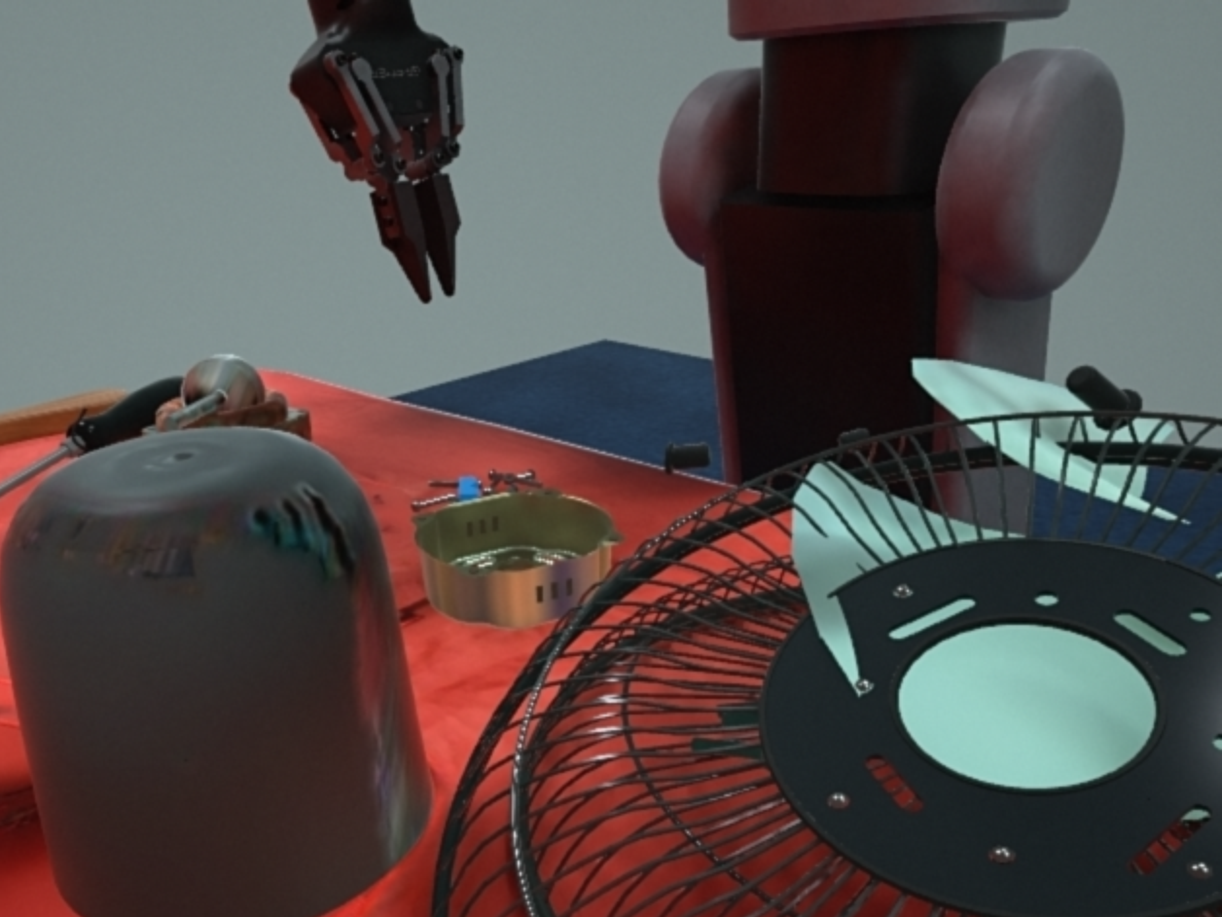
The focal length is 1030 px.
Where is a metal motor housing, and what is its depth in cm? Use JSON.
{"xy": [497, 528], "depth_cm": 46.2}
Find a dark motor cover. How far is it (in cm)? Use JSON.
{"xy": [277, 787], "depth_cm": 25.0}
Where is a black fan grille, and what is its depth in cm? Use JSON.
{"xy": [824, 713], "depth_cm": 21.4}
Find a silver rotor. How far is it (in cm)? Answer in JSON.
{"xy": [232, 378], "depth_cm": 56.4}
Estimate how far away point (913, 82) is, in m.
0.61
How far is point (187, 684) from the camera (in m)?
0.24
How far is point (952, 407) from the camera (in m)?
0.29
